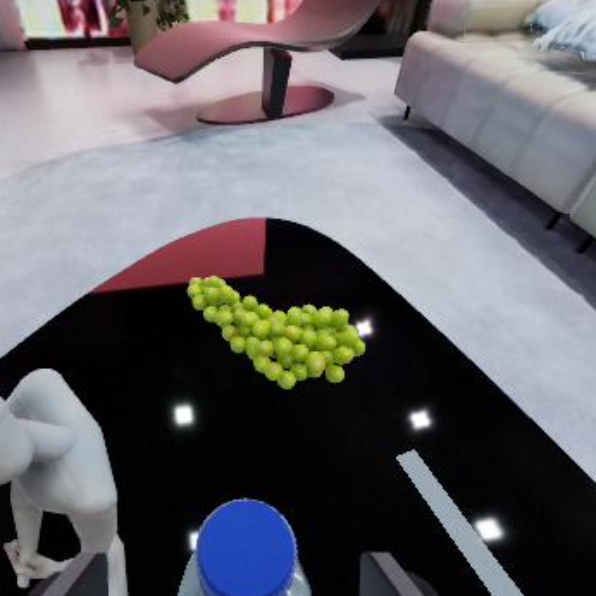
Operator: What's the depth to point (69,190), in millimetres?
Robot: 1570 mm
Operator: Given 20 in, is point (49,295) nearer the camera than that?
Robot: No
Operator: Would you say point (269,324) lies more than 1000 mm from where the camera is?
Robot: No
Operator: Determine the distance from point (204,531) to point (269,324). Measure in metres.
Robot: 0.368 m
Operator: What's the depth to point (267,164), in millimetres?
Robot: 1906 mm
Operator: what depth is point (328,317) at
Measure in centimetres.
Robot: 46.8 cm
